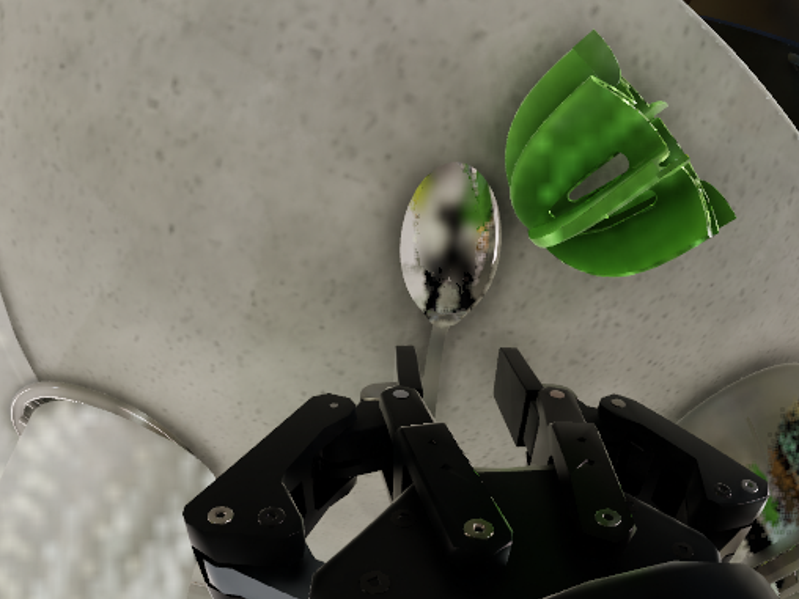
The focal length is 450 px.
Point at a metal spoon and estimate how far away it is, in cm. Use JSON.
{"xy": [466, 246], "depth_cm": 13.3}
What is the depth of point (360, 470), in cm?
12.2
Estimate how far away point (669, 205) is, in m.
0.087
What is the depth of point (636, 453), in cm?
11.8
